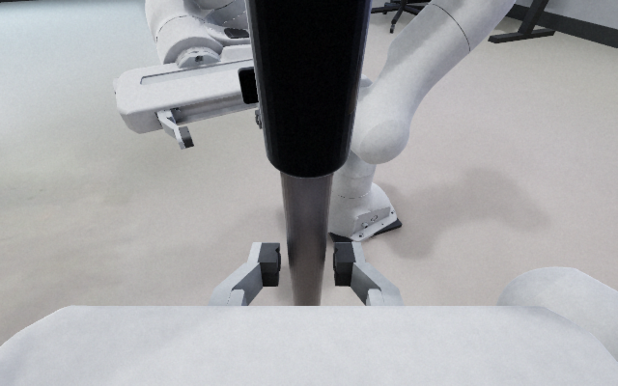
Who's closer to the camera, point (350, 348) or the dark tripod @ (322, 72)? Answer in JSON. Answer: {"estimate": "dark tripod @ (322, 72)"}
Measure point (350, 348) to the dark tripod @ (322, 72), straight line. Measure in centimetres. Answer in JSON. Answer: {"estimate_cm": 8.2}
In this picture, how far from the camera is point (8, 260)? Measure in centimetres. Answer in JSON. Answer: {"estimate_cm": 67.6}
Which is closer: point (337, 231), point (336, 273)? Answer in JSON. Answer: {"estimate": "point (336, 273)"}
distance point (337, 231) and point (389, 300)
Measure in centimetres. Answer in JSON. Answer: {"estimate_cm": 60.6}
